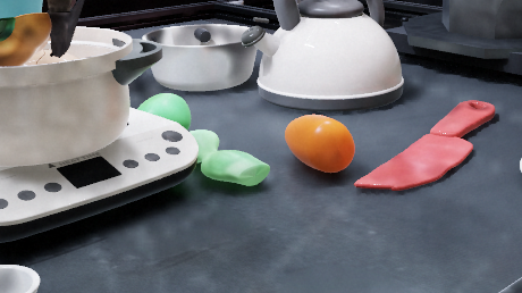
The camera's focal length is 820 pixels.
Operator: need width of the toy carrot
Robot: 33 mm
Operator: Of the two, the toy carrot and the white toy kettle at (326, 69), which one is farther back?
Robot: The white toy kettle
